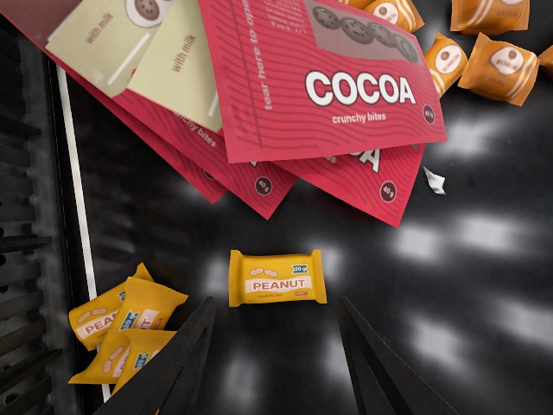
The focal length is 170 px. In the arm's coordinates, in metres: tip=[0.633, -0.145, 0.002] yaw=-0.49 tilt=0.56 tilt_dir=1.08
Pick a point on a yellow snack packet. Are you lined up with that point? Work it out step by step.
Yellow snack packet: at (253, 281)
Spot straight below the gripper: (276, 287)
Gap right in the image ≈ -0.017 m
Gap up in the image ≈ 0.006 m
Image right, in the arm's axes = (cos(yaw), sin(yaw)) = (cos(-0.49), sin(-0.49)) = (0.882, -0.471)
Image up, in the arm's axes = (-sin(yaw), cos(yaw)) = (0.471, 0.882)
Move = gap right × image right + gap up × image up = -0.017 × (0.882, -0.471) + 0.006 × (0.471, 0.882) = (-0.012, 0.013) m
Goal = tip + move = (0.633, -0.145) + (-0.012, 0.013) = (0.621, -0.132) m
Length of the move = √((-0.012)² + 0.013²) = 0.018 m
Lined up (within 0.02 m)? 0.018 < 0.02, so yes
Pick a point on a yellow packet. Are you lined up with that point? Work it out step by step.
Yellow packet: at (146, 302)
Spot straight below the gripper: (276, 287)
Gap right in the image ≈ -0.095 m
Gap up in the image ≈ -0.009 m
Image right, in the arm's axes = (cos(yaw), sin(yaw)) = (cos(-0.49), sin(-0.49)) = (0.882, -0.471)
Image up, in the arm's axes = (-sin(yaw), cos(yaw)) = (0.471, 0.882)
Move = gap right × image right + gap up × image up = -0.095 × (0.882, -0.471) + (-0.009) × (0.471, 0.882) = (-0.088, 0.037) m
Goal = tip + move = (0.633, -0.145) + (-0.088, 0.037) = (0.545, -0.108) m
Length of the move = √((-0.088)² + 0.037²) = 0.095 m
Lined up (within 0.02 m)? 0.095 ≥ 0.02, so no
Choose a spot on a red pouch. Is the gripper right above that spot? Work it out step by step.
Red pouch: at (291, 81)
Spot straight below the gripper: (276, 287)
Gap right in the image ≈ 0.007 m
Gap up in the image ≈ 0.121 m
Image right, in the arm's axes = (cos(yaw), sin(yaw)) = (cos(-0.49), sin(-0.49)) = (0.882, -0.471)
Image up, in the arm's axes = (-sin(yaw), cos(yaw)) = (0.471, 0.882)
Move = gap right × image right + gap up × image up = 0.007 × (0.882, -0.471) + 0.121 × (0.471, 0.882) = (0.063, 0.103) m
Goal = tip + move = (0.633, -0.145) + (0.063, 0.103) = (0.696, -0.042) m
Length of the move = √(0.063² + 0.103²) = 0.121 m
Lined up (within 0.02 m)? 0.121 ≥ 0.02, so no
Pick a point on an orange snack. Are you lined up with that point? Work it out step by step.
Orange snack: at (483, 74)
Spot straight below the gripper: (276, 287)
Gap right in the image ≈ 0.158 m
Gap up in the image ≈ 0.161 m
Image right, in the arm's axes = (cos(yaw), sin(yaw)) = (cos(-0.49), sin(-0.49)) = (0.882, -0.471)
Image up, in the arm's axes = (-sin(yaw), cos(yaw)) = (0.471, 0.882)
Move = gap right × image right + gap up × image up = 0.158 × (0.882, -0.471) + 0.161 × (0.471, 0.882) = (0.215, 0.068) m
Goal = tip + move = (0.633, -0.145) + (0.215, 0.068) = (0.848, -0.077) m
Length of the move = √(0.215² + 0.068²) = 0.225 m
Lined up (within 0.02 m)? 0.225 ≥ 0.02, so no
